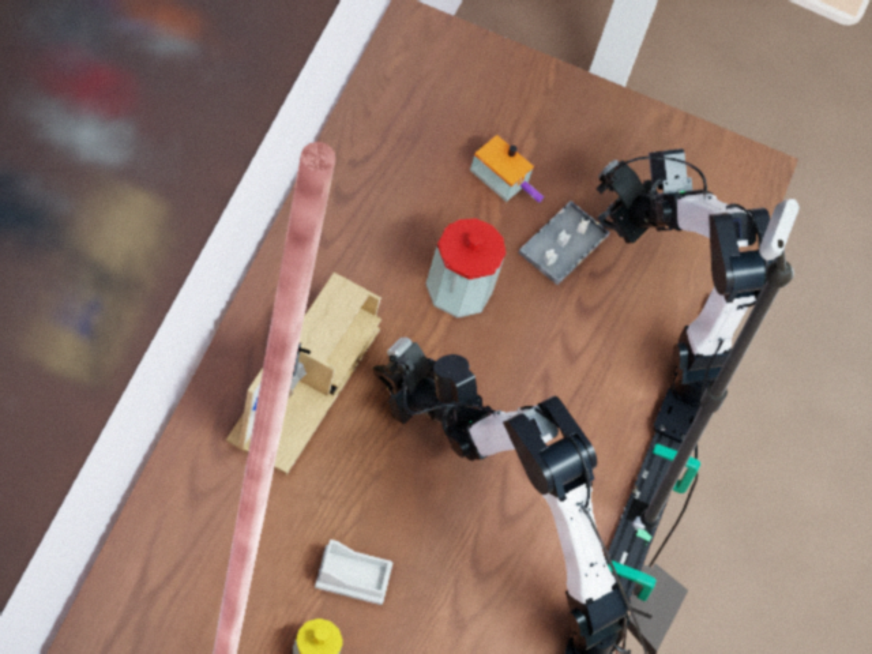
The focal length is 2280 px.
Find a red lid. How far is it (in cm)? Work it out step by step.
Location: (474, 252)
Edge pixels: (443, 235), (502, 260)
Size in pixels = sqrt((502 - 443)^2 + (260 - 235)^2) = 64 px
True size ≈ 10.8 cm
Depth = focal length * true size / size in pixels = 2280 * 10.8 / 64 = 384.8 cm
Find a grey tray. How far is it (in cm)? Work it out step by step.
Location: (566, 232)
Edge pixels: (546, 224), (583, 261)
Size in pixels = sqrt((583 - 546)^2 + (261 - 224)^2) = 52 px
True size ≈ 9.6 cm
Depth = focal length * true size / size in pixels = 2280 * 9.6 / 52 = 420.9 cm
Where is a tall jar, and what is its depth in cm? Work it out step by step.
Location: (451, 290)
Edge pixels: (429, 273), (490, 296)
Size in pixels = sqrt((490 - 429)^2 + (296 - 273)^2) = 65 px
True size ≈ 11.1 cm
Depth = focal length * true size / size in pixels = 2280 * 11.1 / 65 = 389.4 cm
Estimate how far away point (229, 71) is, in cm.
307.2
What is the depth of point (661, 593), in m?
3.733
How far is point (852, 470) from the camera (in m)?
4.699
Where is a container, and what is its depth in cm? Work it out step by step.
Location: (503, 177)
Edge pixels: (481, 148), (519, 181)
Size in pixels = sqrt((519 - 481)^2 + (181 - 148)^2) = 50 px
True size ≈ 9.0 cm
Depth = focal length * true size / size in pixels = 2280 * 9.0 / 50 = 410.4 cm
